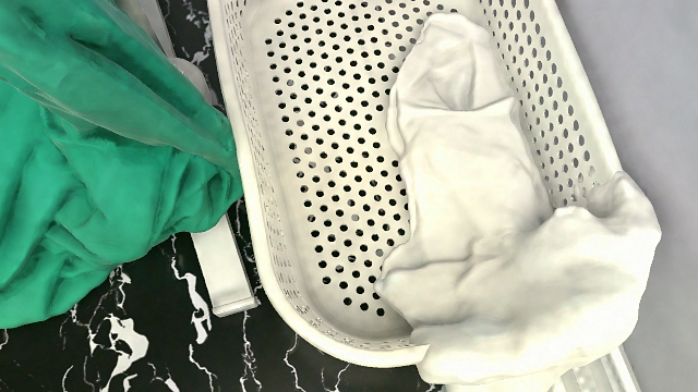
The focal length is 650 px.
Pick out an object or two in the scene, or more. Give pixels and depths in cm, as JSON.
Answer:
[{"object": "clothes rack", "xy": [228, 293], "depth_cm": 45.3}, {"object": "white perforated basket", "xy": [275, 207], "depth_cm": 45.7}, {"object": "white cloth", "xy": [521, 302], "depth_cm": 39.9}]

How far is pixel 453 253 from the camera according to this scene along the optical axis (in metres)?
0.471

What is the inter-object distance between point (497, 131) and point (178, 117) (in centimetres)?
25.1

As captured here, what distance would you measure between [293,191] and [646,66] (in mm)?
257

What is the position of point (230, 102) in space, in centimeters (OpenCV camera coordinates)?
(-7.8, -6.1, 42.5)

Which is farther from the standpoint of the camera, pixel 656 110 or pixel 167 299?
pixel 167 299

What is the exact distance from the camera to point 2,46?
24.5 cm

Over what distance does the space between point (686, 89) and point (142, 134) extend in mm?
304

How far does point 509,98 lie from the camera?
0.508 meters

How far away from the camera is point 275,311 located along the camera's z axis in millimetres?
473

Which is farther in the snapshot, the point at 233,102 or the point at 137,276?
the point at 137,276

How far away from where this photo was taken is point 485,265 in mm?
441

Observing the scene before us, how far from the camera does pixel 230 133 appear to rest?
41.6 cm

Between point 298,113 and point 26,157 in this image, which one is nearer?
point 26,157

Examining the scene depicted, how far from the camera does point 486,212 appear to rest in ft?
1.521

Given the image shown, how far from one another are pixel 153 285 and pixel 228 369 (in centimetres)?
8.4

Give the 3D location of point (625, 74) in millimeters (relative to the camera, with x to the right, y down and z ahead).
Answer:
(180, -79, 422)

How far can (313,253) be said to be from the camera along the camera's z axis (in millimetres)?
479
